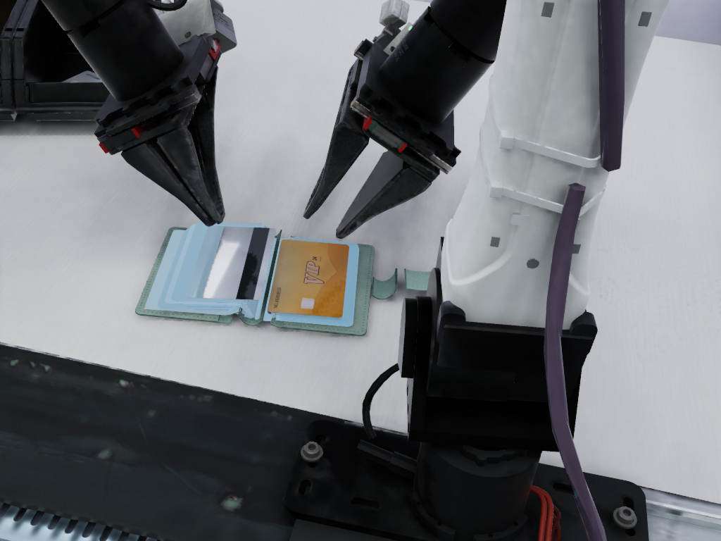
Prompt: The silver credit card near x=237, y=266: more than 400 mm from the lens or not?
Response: yep

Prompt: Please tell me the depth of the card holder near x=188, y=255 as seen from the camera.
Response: Roughly 629 mm from the viewpoint.

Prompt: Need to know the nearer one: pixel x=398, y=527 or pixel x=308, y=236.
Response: Pixel x=398, y=527.

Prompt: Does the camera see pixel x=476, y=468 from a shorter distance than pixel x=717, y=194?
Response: yep

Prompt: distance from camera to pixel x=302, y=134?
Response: I'd estimate 805 mm.

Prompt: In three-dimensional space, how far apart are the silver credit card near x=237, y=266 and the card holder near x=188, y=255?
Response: About 41 mm, straight-line.

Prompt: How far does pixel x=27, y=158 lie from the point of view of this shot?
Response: 744 mm from the camera.

